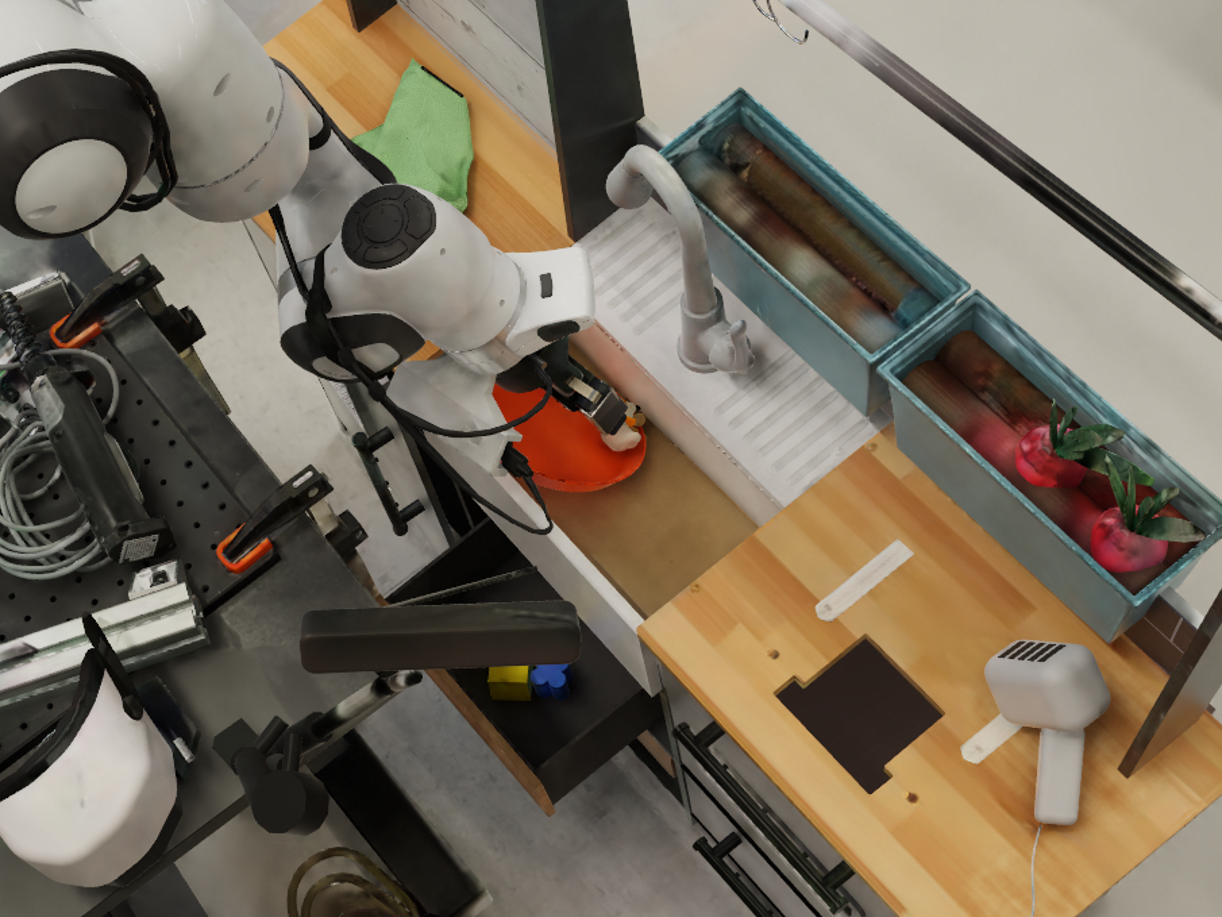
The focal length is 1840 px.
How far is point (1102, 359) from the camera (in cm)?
215.6
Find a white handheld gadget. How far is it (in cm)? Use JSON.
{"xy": [1057, 698], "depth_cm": 135.1}
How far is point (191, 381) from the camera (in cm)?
153.6
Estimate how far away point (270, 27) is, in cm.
258.0
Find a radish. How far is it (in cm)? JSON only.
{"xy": [1117, 546], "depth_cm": 129.7}
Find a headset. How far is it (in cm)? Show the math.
Location: (60, 805)
Edges: (37, 870), (137, 694)
Span in the image = √((137 - 37)² + (870 - 694)²) = 202 px
Physical span ≈ 14.2 cm
Depth = focal length · physical span / span in the image = 1840 · 14.2 / 202 = 129.3 cm
